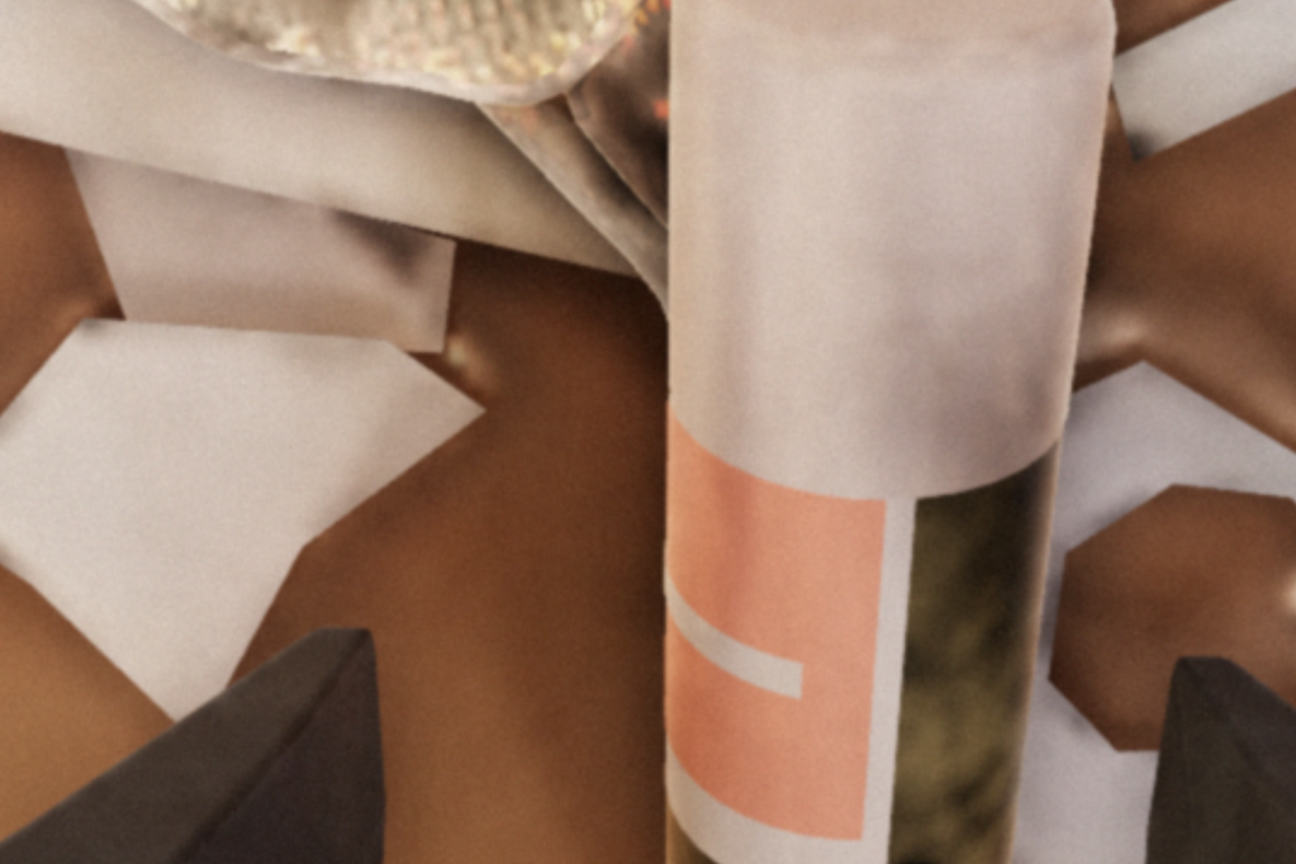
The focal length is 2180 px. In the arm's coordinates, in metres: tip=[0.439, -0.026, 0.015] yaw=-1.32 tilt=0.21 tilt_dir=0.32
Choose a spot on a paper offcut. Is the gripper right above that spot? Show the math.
Paper offcut: pixel (165, 520)
Spot straight below the gripper: (774, 708)
Gap right in the image ≈ -0.034 m
Gap up in the image ≈ 0.007 m
Image right, in the arm's axes = (cos(yaw), sin(yaw)) = (cos(-1.32), sin(-1.32)) = (0.248, -0.969)
Image up, in the arm's axes = (-sin(yaw), cos(yaw)) = (0.969, 0.248)
Move = gap right × image right + gap up × image up = -0.034 × (0.248, -0.969) + 0.007 × (0.969, 0.248) = (-0.002, 0.035) m
Goal = tip + move = (0.439, -0.026) + (-0.002, 0.035) = (0.437, 0.009) m
Length of the move = √((-0.002)² + 0.035²) = 0.035 m
Lined up (within 0.02 m)? 0.035 ≥ 0.02, so no
